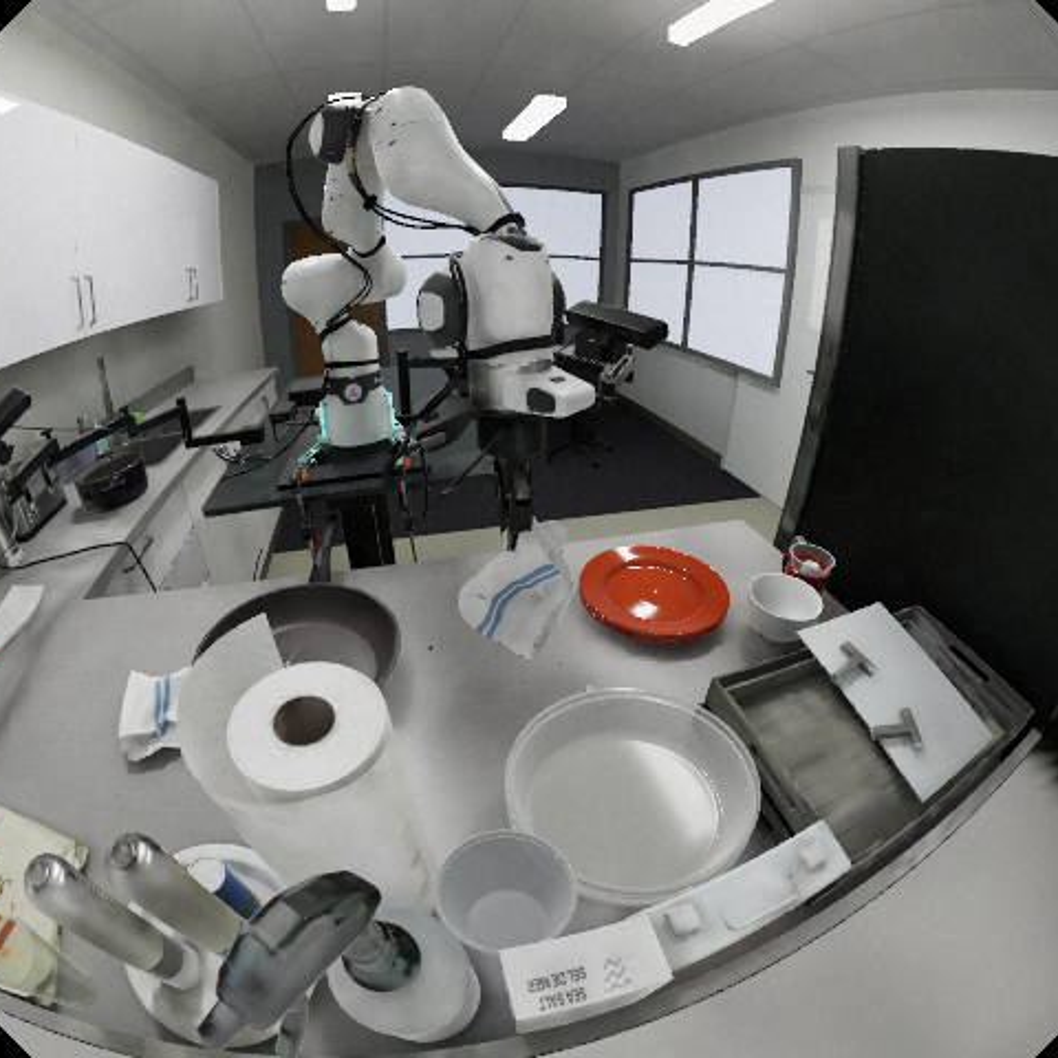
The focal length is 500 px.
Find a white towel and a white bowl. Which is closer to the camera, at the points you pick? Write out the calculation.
White towel: pixel (530, 609), depth ≈ 62.2 cm
White bowl: pixel (794, 605), depth ≈ 77.5 cm
Comparison: 62.2 < 77.5
Closer to the camera: white towel
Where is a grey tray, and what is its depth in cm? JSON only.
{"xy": [823, 713], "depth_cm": 54.1}
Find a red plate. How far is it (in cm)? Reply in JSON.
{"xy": [682, 600], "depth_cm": 81.2}
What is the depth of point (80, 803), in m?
0.390
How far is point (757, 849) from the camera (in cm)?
43.5
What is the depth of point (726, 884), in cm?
30.2
